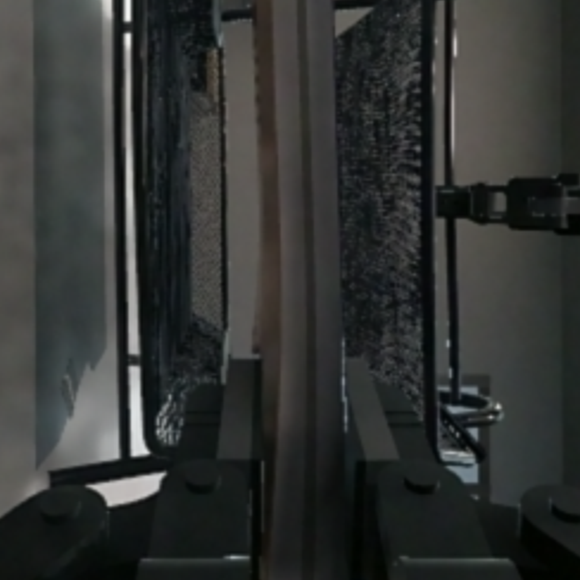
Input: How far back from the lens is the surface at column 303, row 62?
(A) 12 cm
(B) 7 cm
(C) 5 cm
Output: (A) 12 cm
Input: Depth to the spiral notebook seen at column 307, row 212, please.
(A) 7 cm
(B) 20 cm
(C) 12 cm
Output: (C) 12 cm
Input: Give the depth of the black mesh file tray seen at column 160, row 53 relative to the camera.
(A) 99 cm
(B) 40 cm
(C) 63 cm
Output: (B) 40 cm
